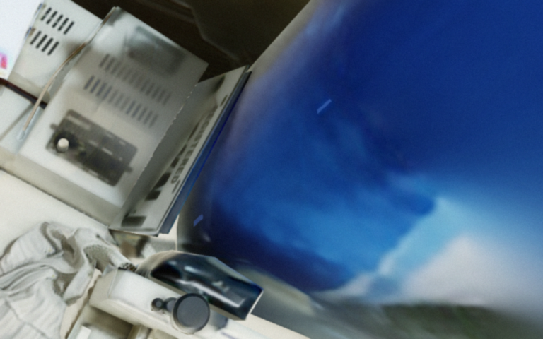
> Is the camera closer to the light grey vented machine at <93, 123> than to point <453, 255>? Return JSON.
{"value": false}
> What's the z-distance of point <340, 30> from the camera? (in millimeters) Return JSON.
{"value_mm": 408}
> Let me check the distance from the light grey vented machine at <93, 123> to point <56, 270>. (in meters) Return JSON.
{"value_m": 0.166}
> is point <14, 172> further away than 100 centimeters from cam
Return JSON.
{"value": false}
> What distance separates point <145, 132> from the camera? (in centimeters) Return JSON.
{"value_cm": 58.6}
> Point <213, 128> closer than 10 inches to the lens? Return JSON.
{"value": false}
